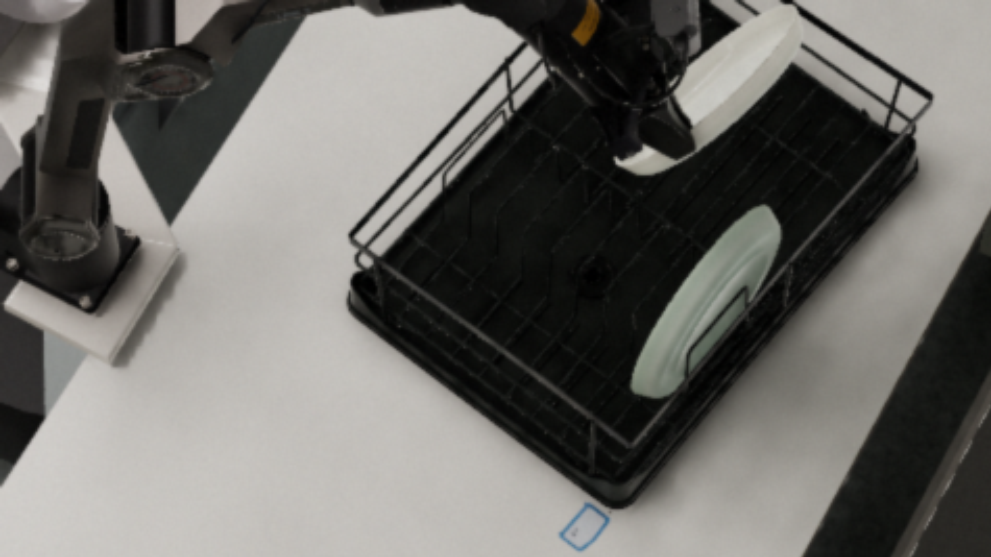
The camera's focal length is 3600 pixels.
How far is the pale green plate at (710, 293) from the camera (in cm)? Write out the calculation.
Physical size ≈ 17.7 cm
Edge pixels: (633, 392), (776, 220)
Size in pixels = sqrt((776 - 633)^2 + (392 - 220)^2) = 224 px
Distance from the camera = focal length * physical size / size in pixels = 3600 * 17.7 / 224 = 284.5 cm
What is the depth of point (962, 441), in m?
3.68
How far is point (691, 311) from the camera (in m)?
2.80
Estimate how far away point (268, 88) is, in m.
3.07
